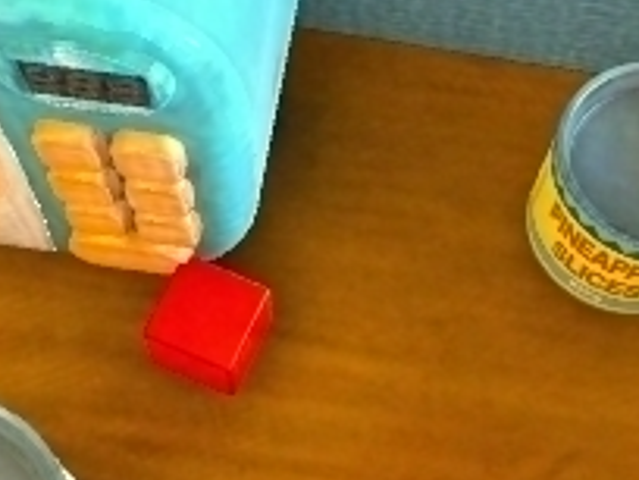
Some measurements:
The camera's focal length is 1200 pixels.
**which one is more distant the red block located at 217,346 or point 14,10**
the red block located at 217,346

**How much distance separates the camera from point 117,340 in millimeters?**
392 mm

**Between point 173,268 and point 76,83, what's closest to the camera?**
point 76,83

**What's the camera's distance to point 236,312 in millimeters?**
365 mm

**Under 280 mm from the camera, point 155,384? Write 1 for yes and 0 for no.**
0

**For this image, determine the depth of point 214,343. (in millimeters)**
362 mm

